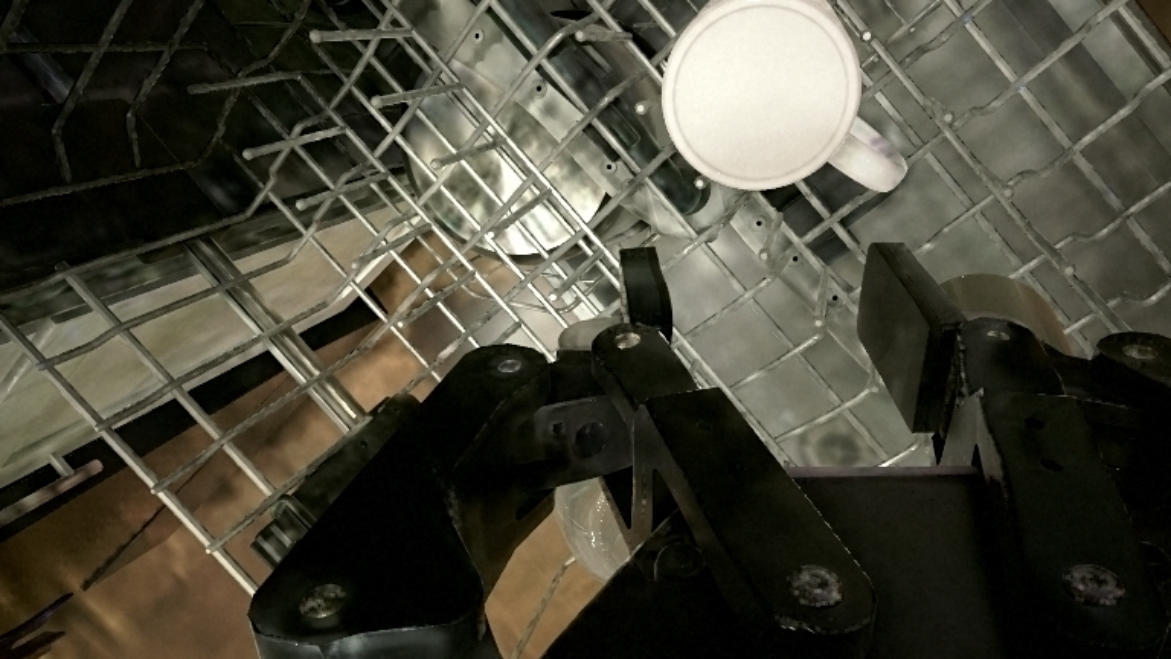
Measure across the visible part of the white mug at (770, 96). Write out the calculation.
Actual span ≈ 8.1 cm
Edge pixels: (661, 96), (861, 96)
Apparent span = 861 − 661 = 200 px
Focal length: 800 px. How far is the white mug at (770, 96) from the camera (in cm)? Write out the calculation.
Distance = focal length × actual span / apparent span = 800 × 8.1 / 200 = 32.4 cm
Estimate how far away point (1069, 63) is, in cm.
71.0
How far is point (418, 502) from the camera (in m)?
0.094
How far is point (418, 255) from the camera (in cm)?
122.1
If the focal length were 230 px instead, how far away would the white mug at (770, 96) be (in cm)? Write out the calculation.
Distance = focal length × actual span / apparent span = 230 × 8.1 / 200 = 9.3 cm
